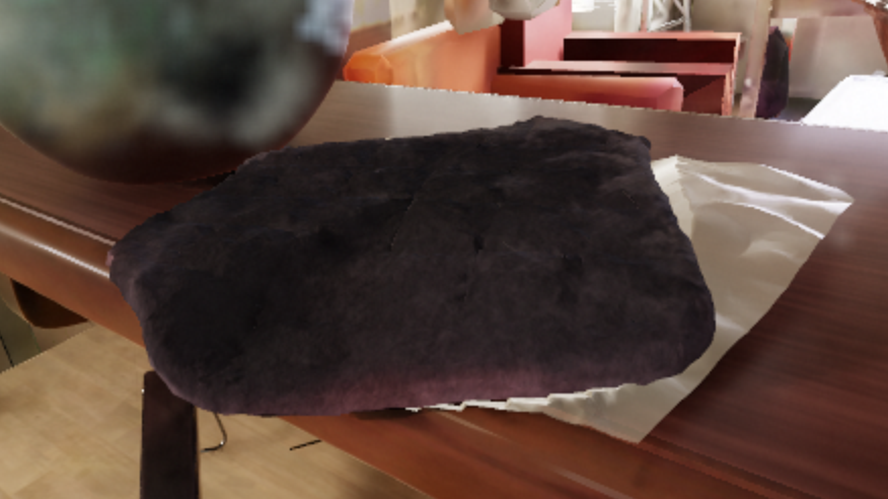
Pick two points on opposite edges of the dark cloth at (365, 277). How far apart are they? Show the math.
True size ~ 16.2 cm
Endpoints: (131, 306), (688, 238)
Size in the image = sqrt((688 - 131)**2 + (306 - 238)**2) = 561 px
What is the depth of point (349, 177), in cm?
27.0
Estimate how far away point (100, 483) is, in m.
0.39
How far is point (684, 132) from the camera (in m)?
0.34
